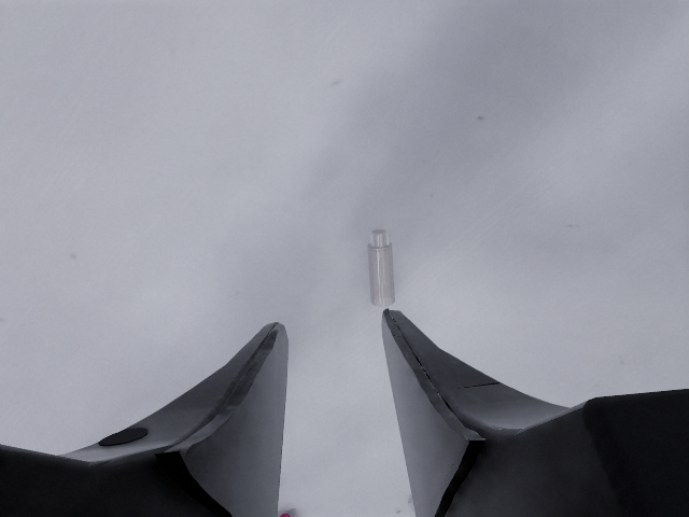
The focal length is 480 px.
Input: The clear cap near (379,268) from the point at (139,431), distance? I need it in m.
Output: Looks like 0.126 m.
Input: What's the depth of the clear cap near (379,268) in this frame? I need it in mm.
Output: Roughly 189 mm.
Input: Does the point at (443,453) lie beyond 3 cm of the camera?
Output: yes
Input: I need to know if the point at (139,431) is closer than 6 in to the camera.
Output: yes
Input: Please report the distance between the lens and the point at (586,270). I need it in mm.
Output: Roughly 195 mm.
